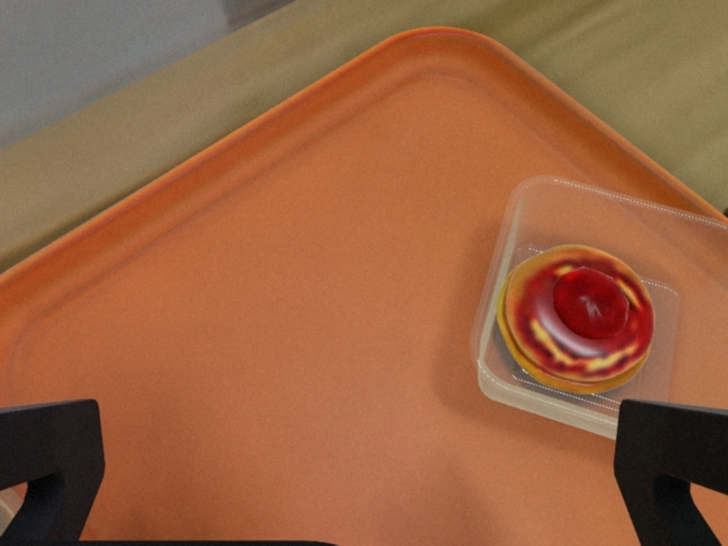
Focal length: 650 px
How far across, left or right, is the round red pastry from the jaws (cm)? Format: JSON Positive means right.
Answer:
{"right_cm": 6}
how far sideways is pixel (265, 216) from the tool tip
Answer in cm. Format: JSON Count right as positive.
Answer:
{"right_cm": -3}
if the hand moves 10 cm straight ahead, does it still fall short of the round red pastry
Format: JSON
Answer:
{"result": false}
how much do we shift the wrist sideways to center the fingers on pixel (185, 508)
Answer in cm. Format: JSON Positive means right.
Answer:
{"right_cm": -5}
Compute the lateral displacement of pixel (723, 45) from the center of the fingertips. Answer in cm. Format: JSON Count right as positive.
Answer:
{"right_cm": 14}
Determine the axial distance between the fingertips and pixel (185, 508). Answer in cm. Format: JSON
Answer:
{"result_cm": 5}
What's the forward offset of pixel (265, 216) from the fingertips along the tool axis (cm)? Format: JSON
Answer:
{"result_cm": 11}
